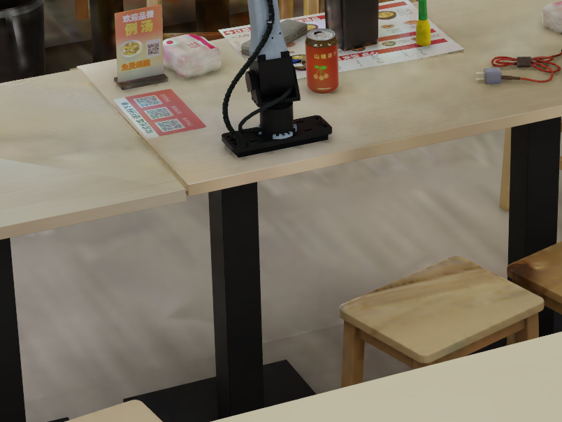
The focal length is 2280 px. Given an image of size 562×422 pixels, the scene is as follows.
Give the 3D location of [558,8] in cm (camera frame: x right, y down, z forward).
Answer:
(56.7, -41.3, 468.3)

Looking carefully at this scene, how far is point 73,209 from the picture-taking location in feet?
13.178

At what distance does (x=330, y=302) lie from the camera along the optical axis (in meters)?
5.223

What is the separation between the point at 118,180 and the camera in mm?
4117

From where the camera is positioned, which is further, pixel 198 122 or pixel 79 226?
pixel 79 226

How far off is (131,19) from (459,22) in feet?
2.380

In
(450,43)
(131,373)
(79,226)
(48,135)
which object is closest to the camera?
(48,135)

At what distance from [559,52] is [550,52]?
1.8cm

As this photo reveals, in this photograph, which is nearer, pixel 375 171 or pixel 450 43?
pixel 450 43

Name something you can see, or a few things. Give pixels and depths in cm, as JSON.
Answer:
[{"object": "red drink can", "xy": [320, 56], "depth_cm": 439.7}, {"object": "standing menu sign", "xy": [131, 59], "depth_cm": 448.2}, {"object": "black chopstick holder", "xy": [340, 10], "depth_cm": 458.2}, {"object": "stool", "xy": [463, 291], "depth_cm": 435.0}]

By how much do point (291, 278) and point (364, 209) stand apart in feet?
1.285

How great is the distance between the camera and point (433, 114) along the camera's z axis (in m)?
4.342

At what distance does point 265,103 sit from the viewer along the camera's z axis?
4184 mm

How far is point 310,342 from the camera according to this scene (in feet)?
16.615

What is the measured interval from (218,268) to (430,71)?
1.889ft

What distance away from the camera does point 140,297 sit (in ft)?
17.269

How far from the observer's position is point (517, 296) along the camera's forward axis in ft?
14.201

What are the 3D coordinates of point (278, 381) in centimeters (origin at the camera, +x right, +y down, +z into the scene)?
(-0.5, 36.6, 489.8)
